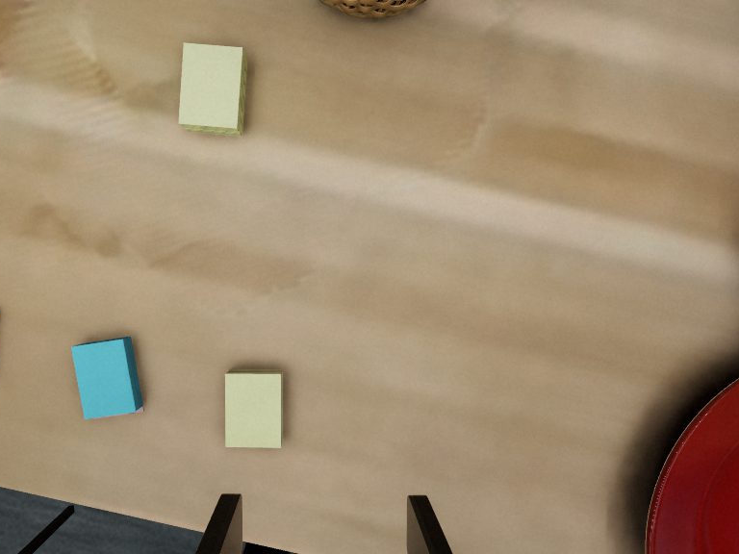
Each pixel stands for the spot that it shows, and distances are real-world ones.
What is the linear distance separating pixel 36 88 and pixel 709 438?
504 millimetres

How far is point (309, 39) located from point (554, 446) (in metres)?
0.335

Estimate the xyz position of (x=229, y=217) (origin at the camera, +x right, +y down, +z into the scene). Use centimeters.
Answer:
(-10.0, -4.1, 21.4)

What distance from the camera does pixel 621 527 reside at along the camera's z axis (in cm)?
26.6

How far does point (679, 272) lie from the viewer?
0.263 meters

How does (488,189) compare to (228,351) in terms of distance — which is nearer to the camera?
(228,351)

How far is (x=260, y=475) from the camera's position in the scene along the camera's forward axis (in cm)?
22.5

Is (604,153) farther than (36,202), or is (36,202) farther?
(604,153)

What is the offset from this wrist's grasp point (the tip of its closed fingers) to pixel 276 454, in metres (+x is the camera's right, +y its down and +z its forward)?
(-0.052, 0.044, 0.111)

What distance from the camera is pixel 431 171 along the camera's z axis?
0.766 feet

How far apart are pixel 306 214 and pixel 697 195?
272mm

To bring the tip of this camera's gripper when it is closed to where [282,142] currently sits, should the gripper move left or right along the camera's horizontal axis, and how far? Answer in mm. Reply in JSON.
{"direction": "left", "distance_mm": 45}

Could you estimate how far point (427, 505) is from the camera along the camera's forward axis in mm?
108

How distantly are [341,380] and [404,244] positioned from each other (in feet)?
0.349

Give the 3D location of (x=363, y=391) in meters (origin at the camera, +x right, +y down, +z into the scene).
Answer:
(-0.008, 0.082, 0.233)

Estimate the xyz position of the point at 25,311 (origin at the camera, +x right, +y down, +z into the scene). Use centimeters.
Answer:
(-24.4, 2.4, 19.5)

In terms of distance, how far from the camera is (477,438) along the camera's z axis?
0.810ft

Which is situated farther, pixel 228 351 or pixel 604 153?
pixel 604 153

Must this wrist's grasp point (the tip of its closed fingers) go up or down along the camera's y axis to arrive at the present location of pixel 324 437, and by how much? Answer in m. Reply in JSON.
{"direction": "down", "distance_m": 0.032}

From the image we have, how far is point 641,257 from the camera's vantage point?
258 mm

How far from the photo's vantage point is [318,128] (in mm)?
220

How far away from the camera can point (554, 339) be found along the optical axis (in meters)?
0.252

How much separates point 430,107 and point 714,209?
0.210 meters

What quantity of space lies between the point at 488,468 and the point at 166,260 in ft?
0.900

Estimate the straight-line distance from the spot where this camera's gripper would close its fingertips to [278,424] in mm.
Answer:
111
